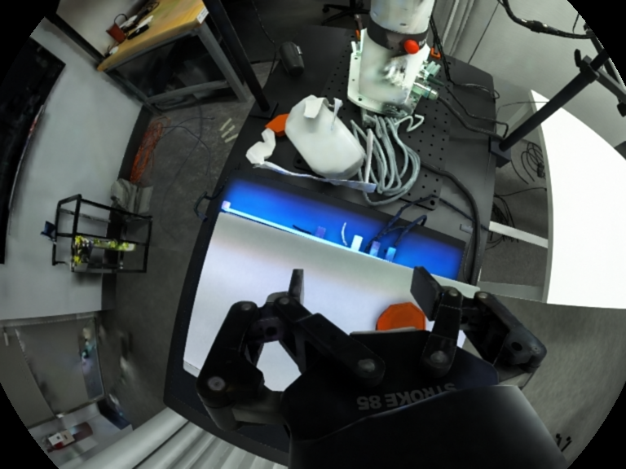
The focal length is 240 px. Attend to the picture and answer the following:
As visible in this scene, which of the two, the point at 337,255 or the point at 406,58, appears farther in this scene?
the point at 406,58

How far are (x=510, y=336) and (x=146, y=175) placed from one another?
204.2 cm

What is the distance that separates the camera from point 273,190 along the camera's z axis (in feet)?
1.245

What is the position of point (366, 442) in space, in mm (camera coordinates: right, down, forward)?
(10, 39, 32)

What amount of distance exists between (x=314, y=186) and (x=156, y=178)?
1566 millimetres

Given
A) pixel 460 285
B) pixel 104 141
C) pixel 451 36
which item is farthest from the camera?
pixel 104 141

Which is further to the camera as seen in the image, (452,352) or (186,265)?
(186,265)

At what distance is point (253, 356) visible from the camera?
0.357ft

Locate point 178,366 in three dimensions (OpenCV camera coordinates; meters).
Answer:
(-0.260, 0.257, 0.362)

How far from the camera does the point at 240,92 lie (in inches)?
52.61

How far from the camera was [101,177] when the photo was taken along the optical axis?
121.2 cm

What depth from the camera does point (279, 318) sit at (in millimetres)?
108

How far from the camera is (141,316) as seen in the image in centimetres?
135.7

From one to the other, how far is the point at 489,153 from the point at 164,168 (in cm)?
185.8

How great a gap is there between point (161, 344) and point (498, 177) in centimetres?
252.9

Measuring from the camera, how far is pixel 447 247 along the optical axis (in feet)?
1.097

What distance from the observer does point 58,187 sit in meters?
0.852
